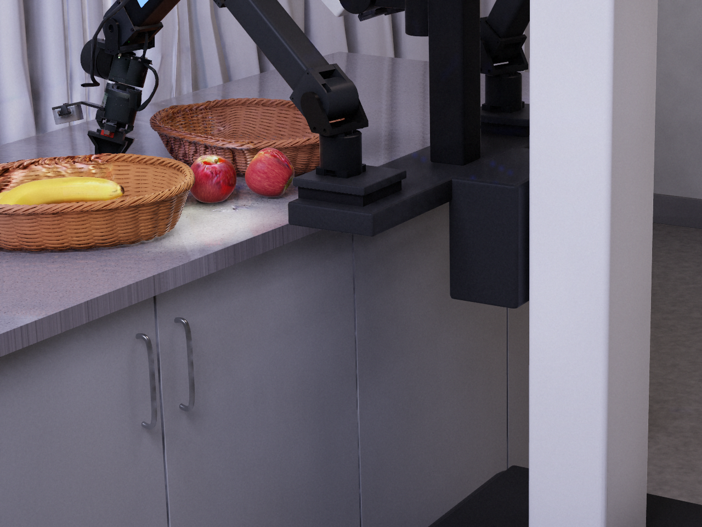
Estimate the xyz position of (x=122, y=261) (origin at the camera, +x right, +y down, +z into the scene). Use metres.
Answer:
(-0.320, -0.003, 2.572)

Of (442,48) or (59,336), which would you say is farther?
(442,48)

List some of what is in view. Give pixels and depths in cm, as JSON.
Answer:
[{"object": "red apple", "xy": [272, 166], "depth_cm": 284.2}]

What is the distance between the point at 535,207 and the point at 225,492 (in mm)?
629

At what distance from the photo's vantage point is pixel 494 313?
331.6 cm

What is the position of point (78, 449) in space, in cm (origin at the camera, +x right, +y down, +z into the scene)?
(-36.8, 25.2, 247.9)

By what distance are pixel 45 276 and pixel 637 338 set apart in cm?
89.6

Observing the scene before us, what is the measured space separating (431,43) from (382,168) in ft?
0.763

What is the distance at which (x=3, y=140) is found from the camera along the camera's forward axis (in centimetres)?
331.4

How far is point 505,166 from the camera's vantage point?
2770mm

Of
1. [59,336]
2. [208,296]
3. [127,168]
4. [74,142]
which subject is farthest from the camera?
[74,142]

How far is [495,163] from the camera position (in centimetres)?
278.8

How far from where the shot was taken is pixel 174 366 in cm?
261.4

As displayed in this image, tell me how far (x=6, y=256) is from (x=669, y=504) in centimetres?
117.0

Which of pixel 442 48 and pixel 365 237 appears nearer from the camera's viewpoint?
pixel 442 48

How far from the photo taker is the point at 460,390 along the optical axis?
10.706 ft

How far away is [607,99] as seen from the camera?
257.3cm

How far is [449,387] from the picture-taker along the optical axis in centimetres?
323.2
